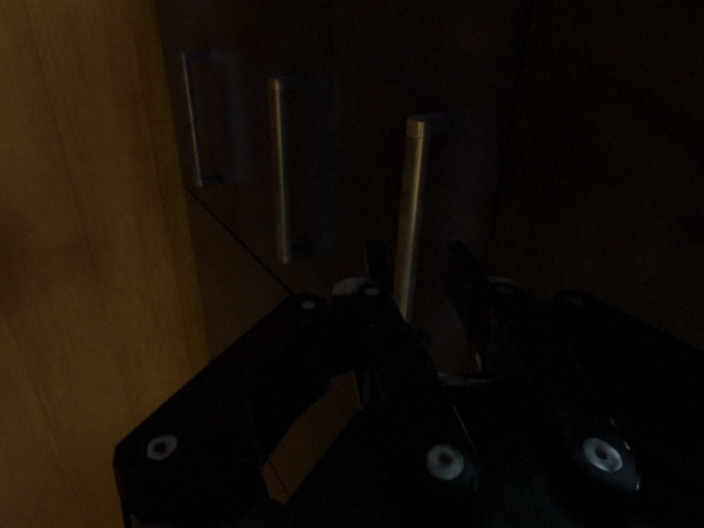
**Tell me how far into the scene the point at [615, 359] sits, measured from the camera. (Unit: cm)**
Depth: 11.4 cm.

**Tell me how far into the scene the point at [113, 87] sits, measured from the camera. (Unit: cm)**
Depth: 66.7 cm.

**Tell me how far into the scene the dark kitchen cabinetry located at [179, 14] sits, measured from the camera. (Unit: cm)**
Depth: 49.3 cm.

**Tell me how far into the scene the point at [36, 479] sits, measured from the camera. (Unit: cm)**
Depth: 96.8 cm.

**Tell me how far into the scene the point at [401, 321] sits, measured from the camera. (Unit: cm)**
Depth: 10.7 cm.

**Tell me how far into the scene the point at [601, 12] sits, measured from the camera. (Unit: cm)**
Depth: 13.4 cm.

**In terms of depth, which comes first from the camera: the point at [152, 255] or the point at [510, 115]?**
The point at [510, 115] is closer.

